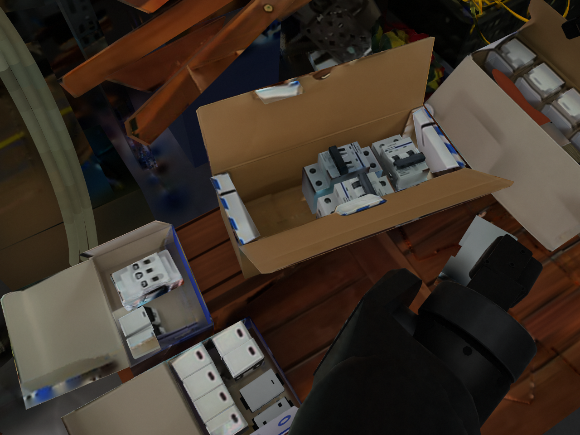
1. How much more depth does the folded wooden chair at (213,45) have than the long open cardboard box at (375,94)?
about 0.181m
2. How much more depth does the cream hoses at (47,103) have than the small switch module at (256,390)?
about 0.253m
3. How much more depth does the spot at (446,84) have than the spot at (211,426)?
about 0.193m
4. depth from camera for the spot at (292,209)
about 0.706m
